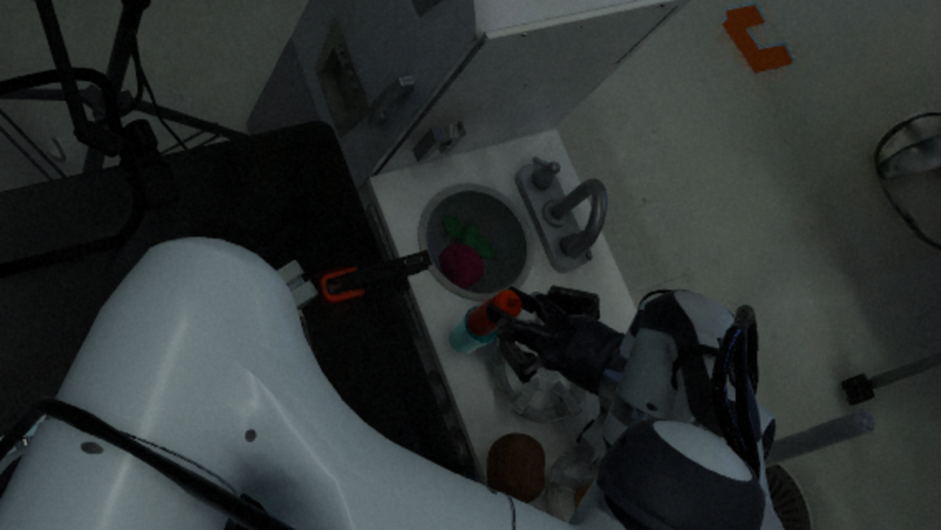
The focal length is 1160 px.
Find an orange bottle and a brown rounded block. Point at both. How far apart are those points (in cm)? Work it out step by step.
Orange bottle: at (484, 328), depth ≈ 138.9 cm
Brown rounded block: at (521, 476), depth ≈ 134.9 cm
Difference across the image ≈ 16.9 cm
Depth difference = 138.9 − 134.9 = 4.0 cm
Straight-line distance = √(difference across the image² + depth difference²) = √(16.9² + 4.0²) = 17.4 cm
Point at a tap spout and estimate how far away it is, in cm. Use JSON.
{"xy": [600, 207], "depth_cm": 144.0}
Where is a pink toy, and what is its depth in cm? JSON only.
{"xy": [461, 254], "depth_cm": 153.9}
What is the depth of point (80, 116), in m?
1.04
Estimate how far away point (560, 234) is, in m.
1.58
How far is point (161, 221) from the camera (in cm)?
106.9
